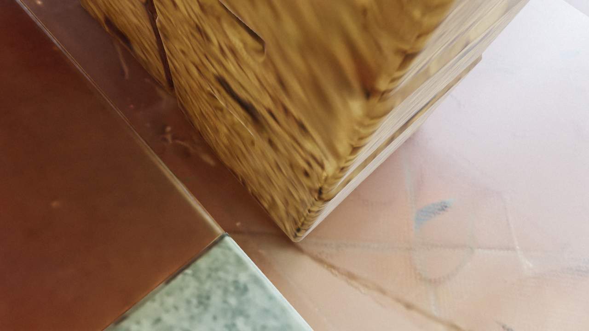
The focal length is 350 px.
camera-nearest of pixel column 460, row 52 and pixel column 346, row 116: pixel column 346, row 116
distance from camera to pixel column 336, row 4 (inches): 8
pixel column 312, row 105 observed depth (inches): 10
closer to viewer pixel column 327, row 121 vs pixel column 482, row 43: pixel column 327, row 121
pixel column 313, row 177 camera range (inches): 13
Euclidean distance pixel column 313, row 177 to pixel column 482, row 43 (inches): 9
